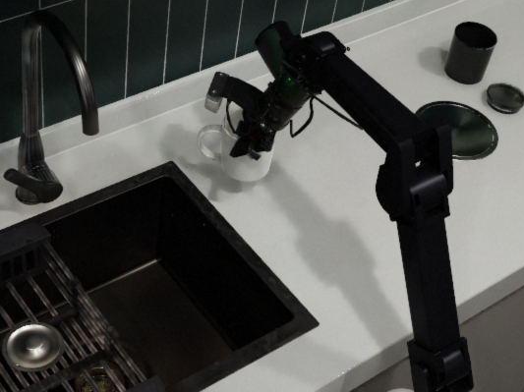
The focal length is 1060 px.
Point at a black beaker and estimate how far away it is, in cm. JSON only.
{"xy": [467, 65], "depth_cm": 204.5}
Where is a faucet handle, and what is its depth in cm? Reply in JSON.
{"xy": [50, 188], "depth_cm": 160.1}
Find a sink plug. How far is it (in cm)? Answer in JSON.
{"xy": [21, 346], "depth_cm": 156.2}
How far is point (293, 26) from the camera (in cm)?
198.0
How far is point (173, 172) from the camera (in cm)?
177.8
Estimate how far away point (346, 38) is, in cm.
209.6
